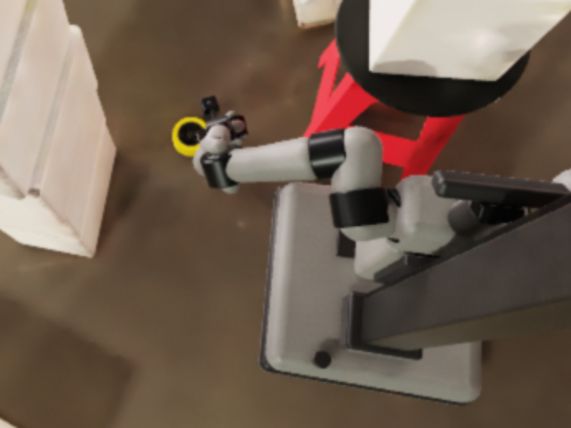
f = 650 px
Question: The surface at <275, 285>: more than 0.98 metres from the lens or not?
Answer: yes

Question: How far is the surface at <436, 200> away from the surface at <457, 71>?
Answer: 0.38 metres

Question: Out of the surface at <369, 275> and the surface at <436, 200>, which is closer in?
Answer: the surface at <436, 200>

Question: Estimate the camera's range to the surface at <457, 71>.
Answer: 1.46 metres

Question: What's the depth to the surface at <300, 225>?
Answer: 1.72 metres

